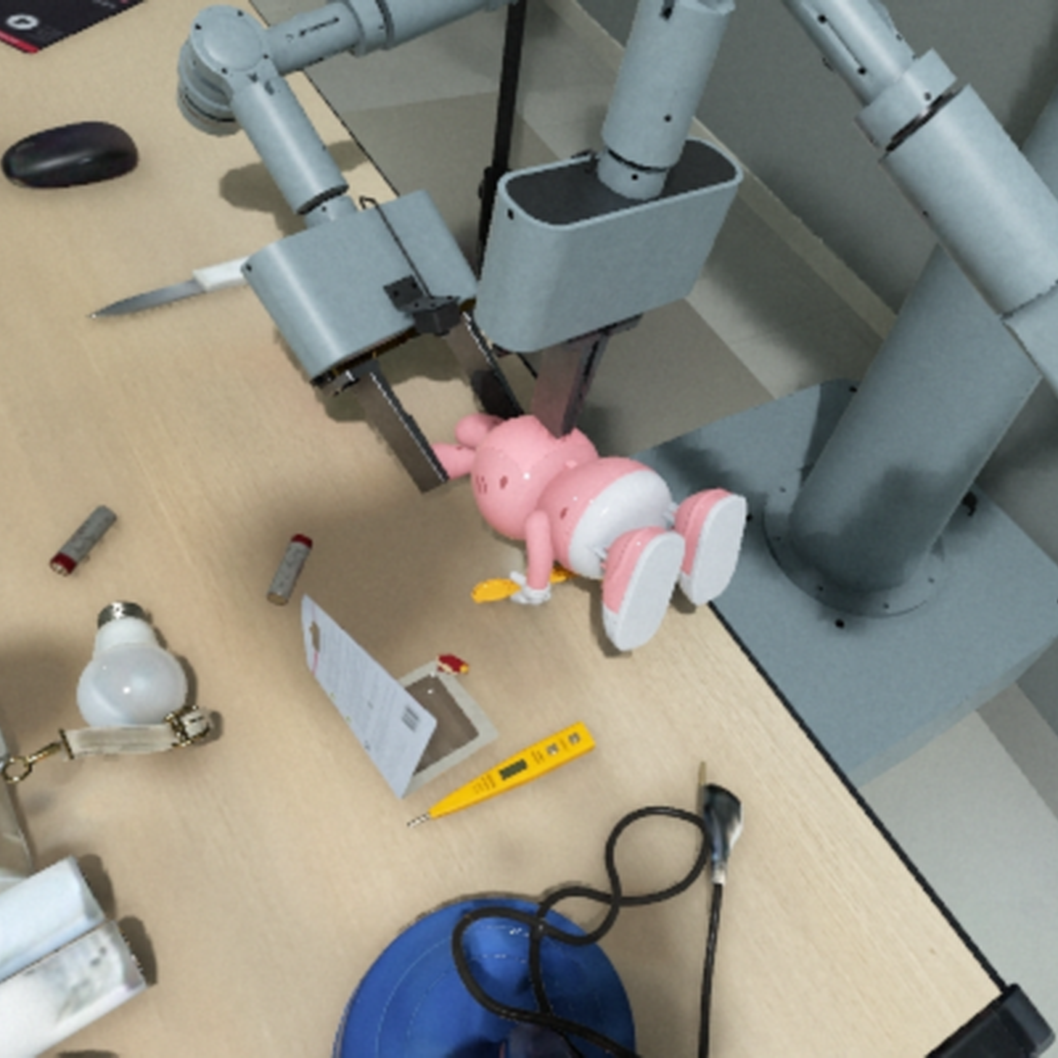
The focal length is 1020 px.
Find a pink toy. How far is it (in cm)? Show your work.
Position in the image: (601, 527)
Edges: (476, 498), (727, 582)
Span in the image = √((727 - 476)² + (582 - 498)²) = 265 px
Real span ≈ 17.6 cm
Distance from the camera = focal length × real span / span in the image = 1020 × 17.6 / 265 = 67.7 cm
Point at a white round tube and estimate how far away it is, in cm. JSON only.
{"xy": [93, 969], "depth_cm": 47.9}
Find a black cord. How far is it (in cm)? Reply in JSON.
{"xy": [726, 815], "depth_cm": 60.8}
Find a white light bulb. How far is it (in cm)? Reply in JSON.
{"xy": [141, 683], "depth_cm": 55.4}
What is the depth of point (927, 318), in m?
1.027
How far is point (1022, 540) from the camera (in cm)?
142.4
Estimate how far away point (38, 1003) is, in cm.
46.6
